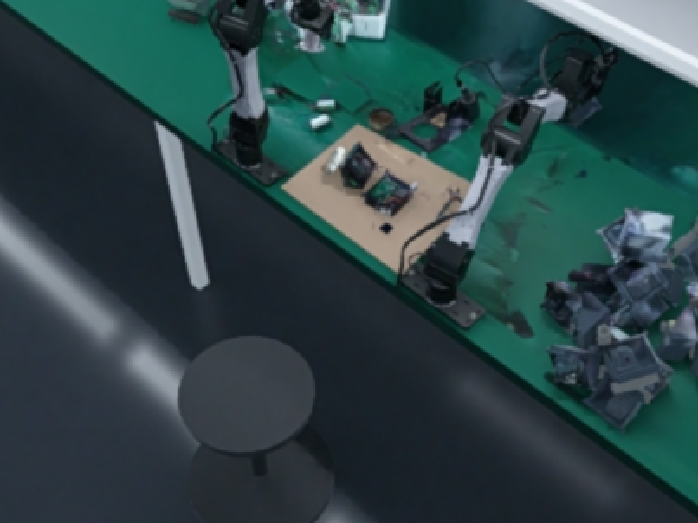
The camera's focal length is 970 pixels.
How far does the spot at pixel (260, 11) sit from the black stand seen at (461, 116)? Measure in m. Leave out the unit.
0.60

Please identify which of the spot at pixel (260, 11) and the black stand seen at (461, 116) is nearest the camera.
spot at pixel (260, 11)

Estimate the camera's range to the white box seen at (355, 26). Measure in m. Leave out the unit.
2.71

What's the 3D distance the white box seen at (355, 26) to the open grey housing seen at (568, 362)? Measure in m. Leave out the unit.
1.23

